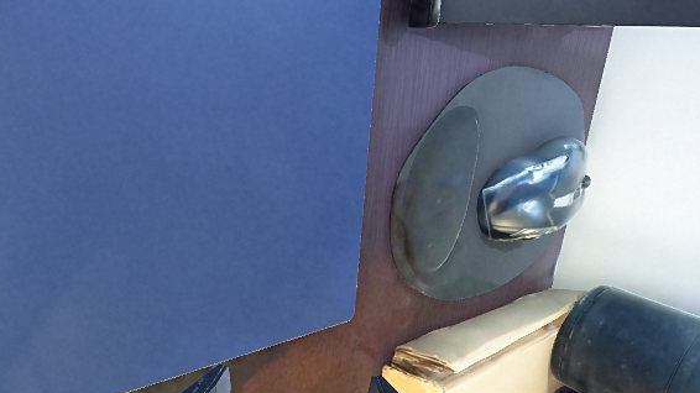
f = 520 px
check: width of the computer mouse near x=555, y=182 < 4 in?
Yep.
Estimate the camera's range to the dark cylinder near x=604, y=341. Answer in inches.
Approx. 16.0 in.
